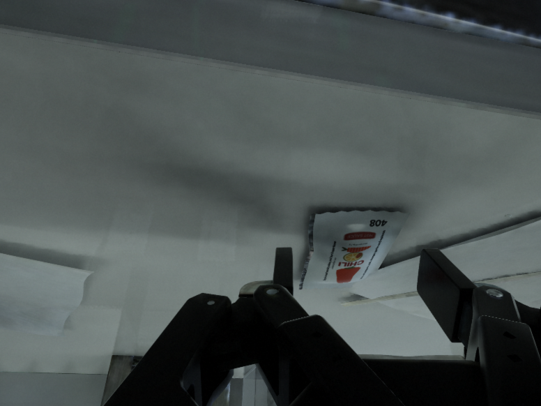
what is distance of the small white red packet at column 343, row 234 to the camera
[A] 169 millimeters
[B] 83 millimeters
A
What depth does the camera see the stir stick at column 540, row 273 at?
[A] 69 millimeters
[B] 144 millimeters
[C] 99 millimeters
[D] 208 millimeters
D
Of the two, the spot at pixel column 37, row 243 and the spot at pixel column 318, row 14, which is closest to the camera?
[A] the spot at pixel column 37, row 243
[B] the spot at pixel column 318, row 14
B
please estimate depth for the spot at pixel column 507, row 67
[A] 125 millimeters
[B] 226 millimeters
A
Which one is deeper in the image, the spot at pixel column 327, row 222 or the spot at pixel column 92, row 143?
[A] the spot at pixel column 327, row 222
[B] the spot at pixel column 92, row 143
A
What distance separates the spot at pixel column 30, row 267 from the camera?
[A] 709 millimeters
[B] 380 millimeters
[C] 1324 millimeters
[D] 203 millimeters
D
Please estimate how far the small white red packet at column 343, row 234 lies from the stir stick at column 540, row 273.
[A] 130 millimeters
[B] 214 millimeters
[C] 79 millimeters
A
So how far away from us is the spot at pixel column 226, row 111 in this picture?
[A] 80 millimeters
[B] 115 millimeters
B
